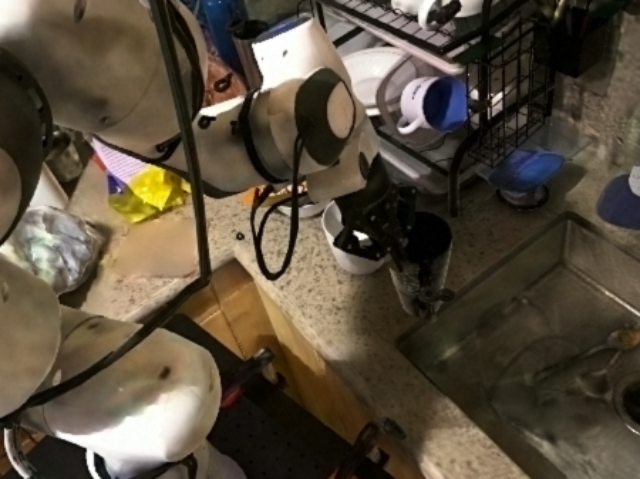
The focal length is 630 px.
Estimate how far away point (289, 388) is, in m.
1.56
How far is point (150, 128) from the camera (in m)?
0.43
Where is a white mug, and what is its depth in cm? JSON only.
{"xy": [444, 114], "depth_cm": 115.4}
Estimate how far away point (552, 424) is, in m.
0.97
